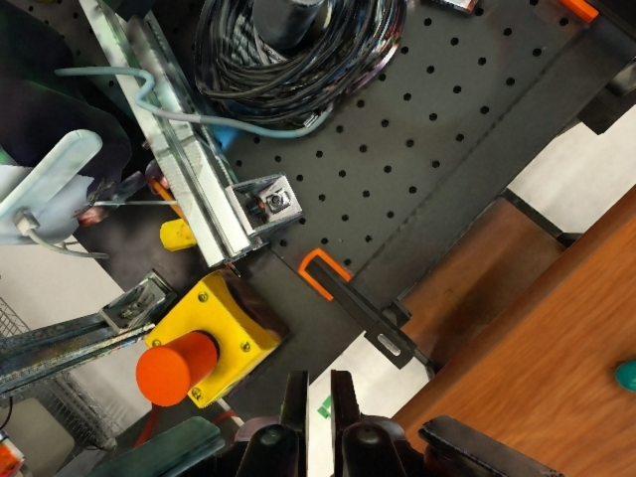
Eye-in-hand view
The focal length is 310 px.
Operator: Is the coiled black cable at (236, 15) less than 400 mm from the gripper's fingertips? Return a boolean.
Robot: true
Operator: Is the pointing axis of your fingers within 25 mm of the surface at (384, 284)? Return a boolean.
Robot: false
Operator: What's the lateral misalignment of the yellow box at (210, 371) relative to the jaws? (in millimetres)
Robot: left: 75 mm
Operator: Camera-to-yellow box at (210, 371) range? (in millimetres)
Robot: 216 mm
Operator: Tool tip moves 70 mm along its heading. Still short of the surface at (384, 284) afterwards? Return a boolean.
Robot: true
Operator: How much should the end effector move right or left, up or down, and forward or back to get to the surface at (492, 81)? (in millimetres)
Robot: right: 127 mm / up: 174 mm / forward: 112 mm
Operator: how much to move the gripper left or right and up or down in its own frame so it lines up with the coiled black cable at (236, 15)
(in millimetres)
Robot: left: 66 mm / up: 237 mm
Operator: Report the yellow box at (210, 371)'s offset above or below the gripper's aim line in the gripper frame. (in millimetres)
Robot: down: 32 mm
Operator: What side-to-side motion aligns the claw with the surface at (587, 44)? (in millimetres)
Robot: right: 195 mm
